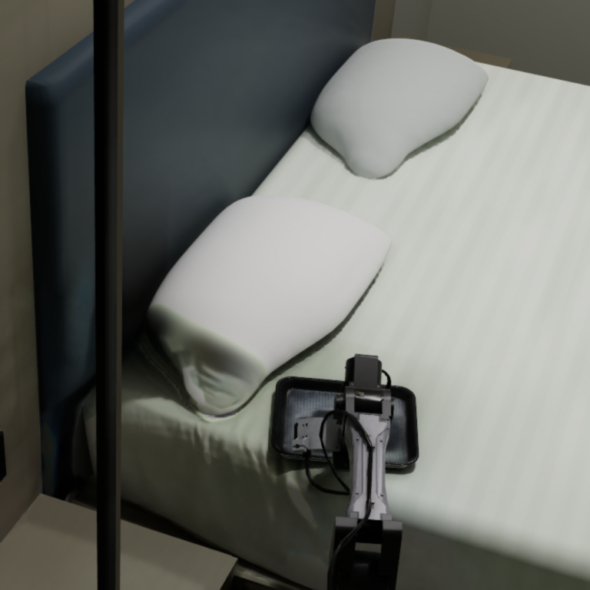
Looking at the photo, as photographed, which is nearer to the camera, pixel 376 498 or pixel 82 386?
pixel 376 498

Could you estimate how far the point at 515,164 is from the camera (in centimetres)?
312.4

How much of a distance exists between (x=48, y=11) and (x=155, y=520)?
37.26 inches

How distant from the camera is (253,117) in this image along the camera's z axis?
9.276 feet

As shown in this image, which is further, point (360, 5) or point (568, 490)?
point (360, 5)

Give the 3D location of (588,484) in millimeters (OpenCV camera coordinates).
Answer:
(493, 319, 2180)

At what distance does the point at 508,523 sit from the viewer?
6.844 ft

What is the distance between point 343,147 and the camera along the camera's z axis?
3056 mm

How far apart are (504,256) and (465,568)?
2.824ft

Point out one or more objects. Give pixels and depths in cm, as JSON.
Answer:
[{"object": "white cushion", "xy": [208, 315], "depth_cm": 232.3}]

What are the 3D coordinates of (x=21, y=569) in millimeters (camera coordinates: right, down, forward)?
(-456, 459, 2164)

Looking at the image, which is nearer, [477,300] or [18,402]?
[18,402]

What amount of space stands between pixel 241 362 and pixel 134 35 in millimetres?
590

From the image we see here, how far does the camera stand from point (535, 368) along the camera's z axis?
2.44 meters

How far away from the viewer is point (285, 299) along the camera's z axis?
237.4 cm

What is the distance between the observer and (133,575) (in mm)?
2173

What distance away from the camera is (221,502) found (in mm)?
2255

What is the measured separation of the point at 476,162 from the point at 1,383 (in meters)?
1.47
